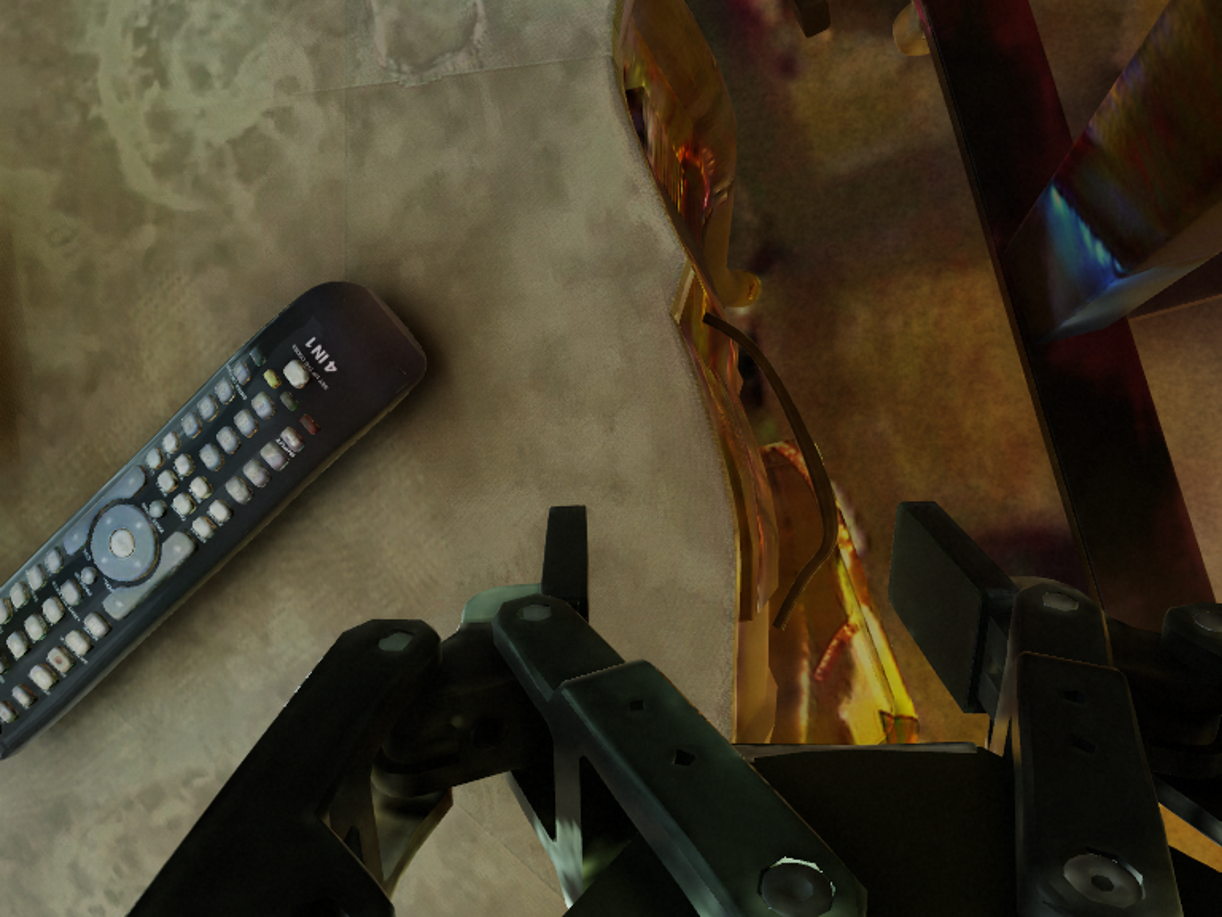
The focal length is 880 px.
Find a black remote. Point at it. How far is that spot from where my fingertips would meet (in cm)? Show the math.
Where the fingertips would meet: pixel (735, 538), depth ≈ 17.3 cm
Black remote: pixel (268, 413), depth ≈ 27.6 cm
Ahead = object depth − fingertip depth = 27.6 − 17.3 = 10.3 cm
Right of the fingertips ≈ -13.2 cm
Down from the fingertips ≈ -3.0 cm
Total distance = √(ahead² + right² + down²) = √(10.3² + (-13.2)² + (-3.0)²) = 17.0 cm
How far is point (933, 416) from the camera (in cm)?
79.6
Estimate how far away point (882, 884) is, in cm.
8.0
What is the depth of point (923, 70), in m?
0.813
